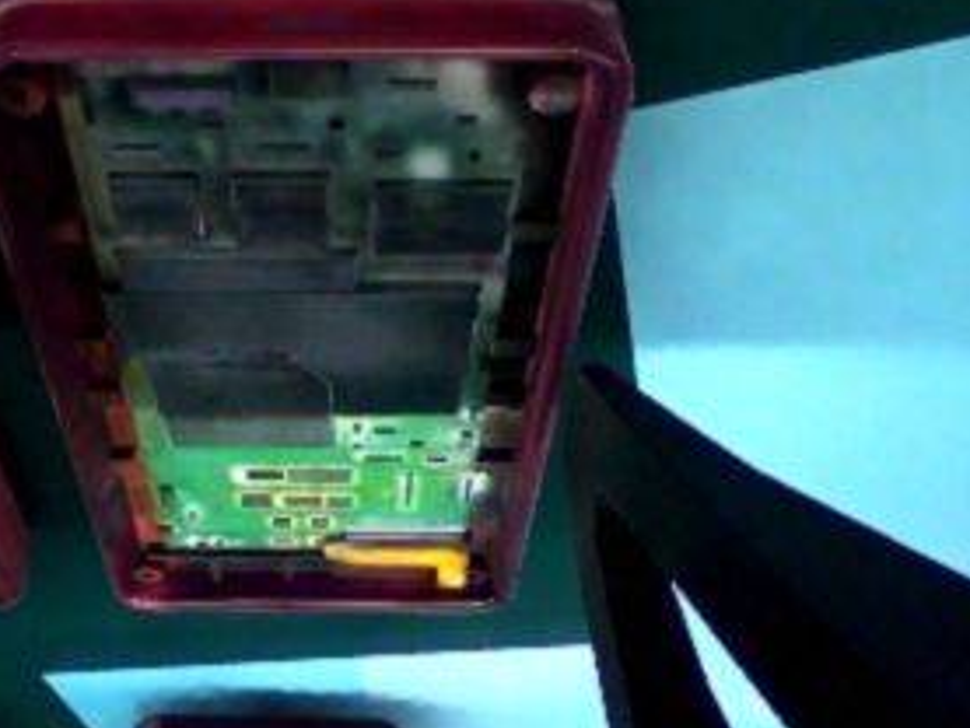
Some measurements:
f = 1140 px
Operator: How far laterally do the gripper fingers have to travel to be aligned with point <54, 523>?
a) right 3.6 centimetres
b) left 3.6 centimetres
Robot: b) left 3.6 centimetres
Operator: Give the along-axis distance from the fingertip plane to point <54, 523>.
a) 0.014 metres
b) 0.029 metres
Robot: b) 0.029 metres
